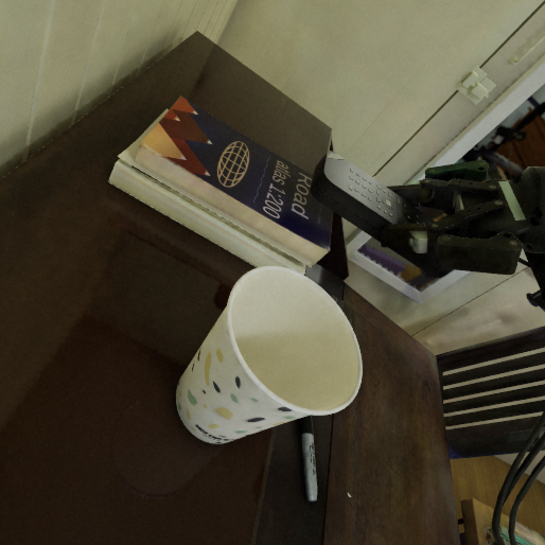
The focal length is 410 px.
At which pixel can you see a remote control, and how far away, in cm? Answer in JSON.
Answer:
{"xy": [327, 183], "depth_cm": 34.8}

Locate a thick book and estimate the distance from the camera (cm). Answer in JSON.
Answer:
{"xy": [231, 166], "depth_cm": 38.0}

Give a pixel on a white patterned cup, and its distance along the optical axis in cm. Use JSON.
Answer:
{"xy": [245, 388], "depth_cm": 20.4}

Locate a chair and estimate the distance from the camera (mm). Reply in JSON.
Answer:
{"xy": [504, 348], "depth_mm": 1231}

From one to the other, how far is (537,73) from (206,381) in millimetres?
1081

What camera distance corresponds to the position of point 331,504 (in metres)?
0.592

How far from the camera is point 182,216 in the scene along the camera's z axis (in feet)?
1.220

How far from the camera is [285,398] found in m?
0.279

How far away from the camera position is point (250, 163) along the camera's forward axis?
0.400m

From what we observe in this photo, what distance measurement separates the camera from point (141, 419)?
26.2cm

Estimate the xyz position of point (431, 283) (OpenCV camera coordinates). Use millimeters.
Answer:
(551, 38, 1421)

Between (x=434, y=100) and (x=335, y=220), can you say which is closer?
(x=335, y=220)

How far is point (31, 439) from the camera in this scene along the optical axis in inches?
8.85

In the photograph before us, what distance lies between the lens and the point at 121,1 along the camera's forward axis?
1.259 ft

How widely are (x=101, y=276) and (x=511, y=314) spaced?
1.539m

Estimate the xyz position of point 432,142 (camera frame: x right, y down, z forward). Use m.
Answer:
(0.436, -0.356, 1.106)

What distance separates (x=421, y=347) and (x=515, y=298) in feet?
2.125

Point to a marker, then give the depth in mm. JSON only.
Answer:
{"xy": [310, 459], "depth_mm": 593}

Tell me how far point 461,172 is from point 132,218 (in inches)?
12.58

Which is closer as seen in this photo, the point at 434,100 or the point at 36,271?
the point at 36,271

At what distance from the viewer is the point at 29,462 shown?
0.219 m

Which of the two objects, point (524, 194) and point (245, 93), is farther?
point (245, 93)
